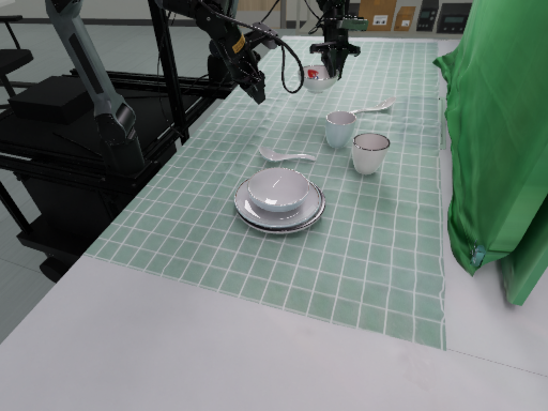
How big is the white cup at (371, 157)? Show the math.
Actual size ≈ 9.2 cm
Endpoints: (371, 132), (371, 173)
Size in the image = 173 - 132 = 41 px
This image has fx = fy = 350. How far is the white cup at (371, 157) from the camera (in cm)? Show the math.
Depth = focal length × actual size / size in the image = 350 × 9.2 / 41 = 78.5 cm
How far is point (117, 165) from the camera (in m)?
0.861
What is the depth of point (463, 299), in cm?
55.4
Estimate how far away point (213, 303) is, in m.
0.592
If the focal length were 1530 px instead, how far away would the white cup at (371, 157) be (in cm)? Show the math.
Depth = focal length × actual size / size in the image = 1530 × 9.2 / 41 = 343.3 cm
